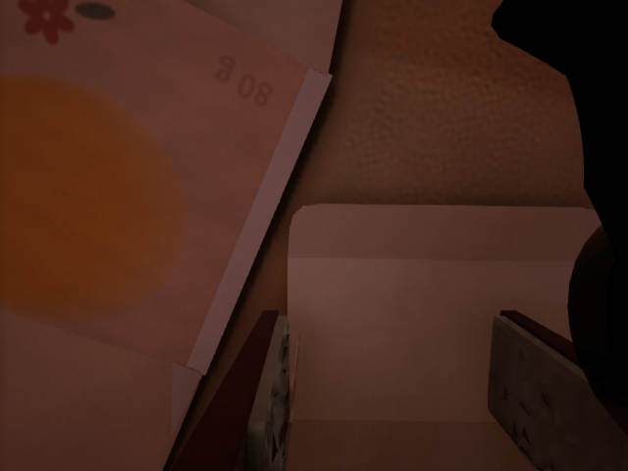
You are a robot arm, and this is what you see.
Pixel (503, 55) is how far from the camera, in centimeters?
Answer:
9.4cm
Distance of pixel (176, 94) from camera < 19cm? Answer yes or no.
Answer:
Yes
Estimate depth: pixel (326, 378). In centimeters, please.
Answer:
10.4cm
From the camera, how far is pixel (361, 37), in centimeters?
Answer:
9.3cm
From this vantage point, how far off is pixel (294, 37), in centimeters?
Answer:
8.6cm
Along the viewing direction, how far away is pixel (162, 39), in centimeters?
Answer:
8.2cm
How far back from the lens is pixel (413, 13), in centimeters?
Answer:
9.2cm
